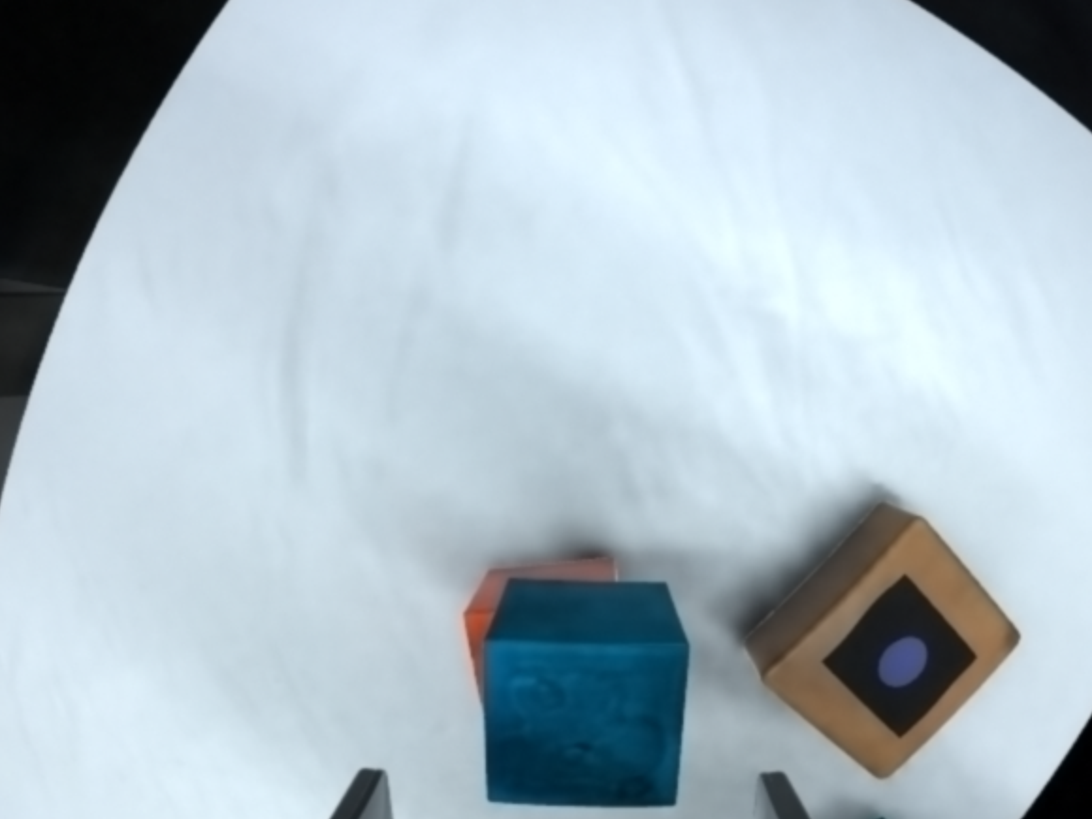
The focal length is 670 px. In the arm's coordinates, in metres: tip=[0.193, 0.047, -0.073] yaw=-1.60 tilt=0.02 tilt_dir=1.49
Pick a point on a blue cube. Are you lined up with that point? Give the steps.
Blue cube: pixel (582, 706)
Going straight down, the gripper lands at: (572, 752)
Gap right in the image ≈ 0.003 m
Gap up in the image ≈ 0.015 m
Image right, in the arm's axes = (cos(yaw), sin(yaw)) = (cos(-1.60), sin(-1.60)) = (-0.029, -1.000)
Image up, in the arm's axes = (-sin(yaw), cos(yaw)) = (1.000, -0.029)
Move = gap right × image right + gap up × image up = 0.003 × (-0.029, -1.000) + 0.015 × (1.000, -0.029) = (0.015, -0.003) m
New position = tip + move = (0.193, 0.047) + (0.015, -0.003) = (0.208, 0.044) m
Distance to move = √(0.015² + (-0.003)²) = 0.015 m
Lined up (within 0.02 m)? 0.015 < 0.02, so yes
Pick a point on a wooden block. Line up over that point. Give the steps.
Wooden block: pixel (859, 673)
Going straight down, the gripper lands at: (572, 752)
Gap right in the image ≈ 0.111 m
Gap up in the image ≈ -0.017 m, ignoring height (the point only appears above the landing spot because of the viewpoint)
Image right, in the arm's axes = (cos(yaw), sin(yaw)) = (cos(-1.60), sin(-1.60)) = (-0.029, -1.000)
Image up, in the arm's axes = (-sin(yaw), cos(yaw)) = (1.000, -0.029)
Move = gap right × image right + gap up × image up = 0.111 × (-0.029, -1.000) + (-0.017) × (1.000, -0.029) = (-0.020, -0.111) m
New position = tip + move = (0.193, 0.047) + (-0.020, -0.111) = (0.173, -0.064) m
Distance to move = √((-0.020)² + (-0.111)²) = 0.113 m
Lined up already (within 0.02 m)? 0.113 ≥ 0.02, so no
